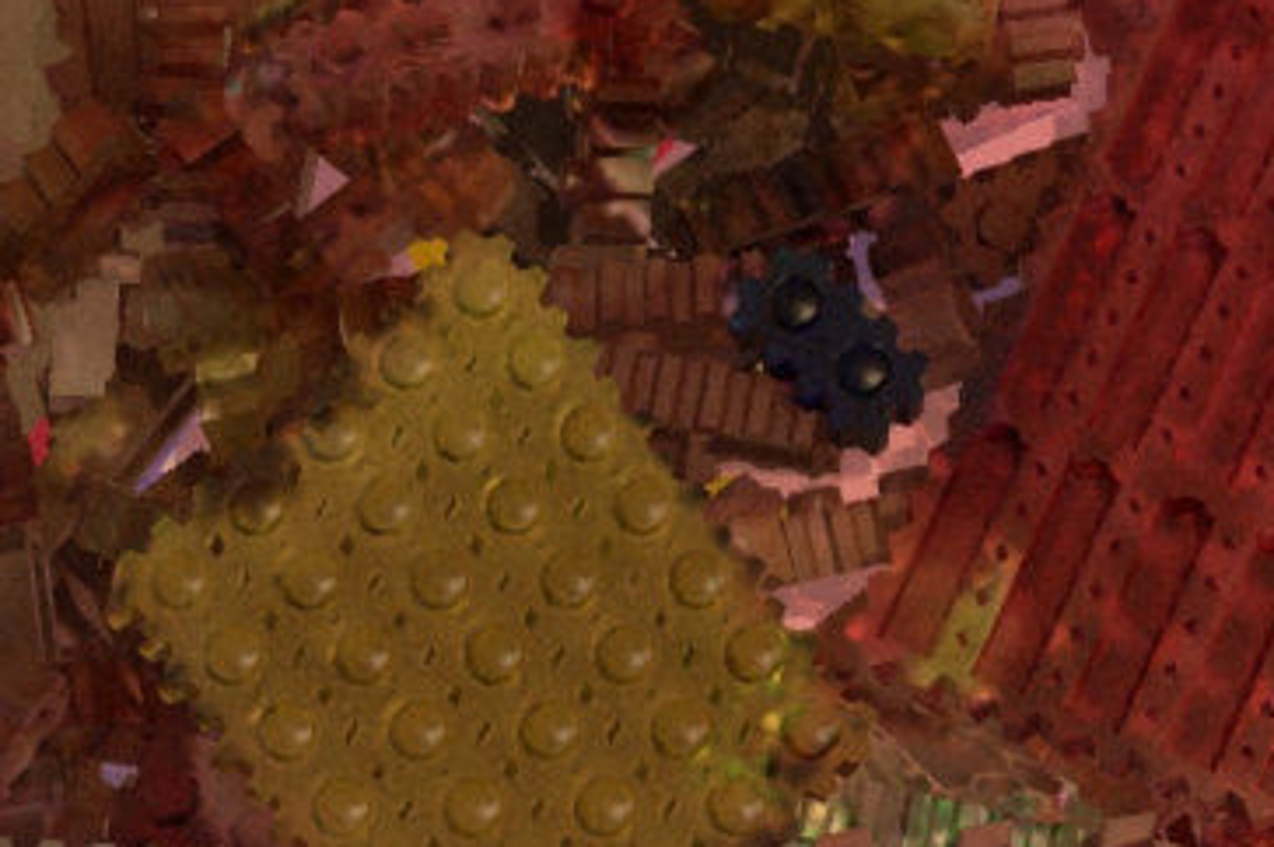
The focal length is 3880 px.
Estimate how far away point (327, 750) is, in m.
0.284
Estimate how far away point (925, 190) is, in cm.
30.7
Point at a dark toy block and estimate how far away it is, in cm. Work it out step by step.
Position in the image: (859, 404)
Edge pixels: (756, 276), (906, 426)
Apparent size = sqrt((906 - 756)**2 + (426 - 276)**2) = 212 px
Actual size ~ 1.6 cm
Depth = focal length * actual size / apparent size = 3880 * 1.6 / 212 = 29.3 cm
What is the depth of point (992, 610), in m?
0.288
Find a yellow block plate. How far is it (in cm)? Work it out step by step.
Position in the image: (579, 719)
Edge pixels: (273, 836), (703, 510)
Apparent size = sqrt((703 - 273)**2 + (836 - 510)**2) = 540 px
Actual size ~ 4.0 cm
Depth = focal length * actual size / apparent size = 3880 * 4.0 / 540 = 28.7 cm
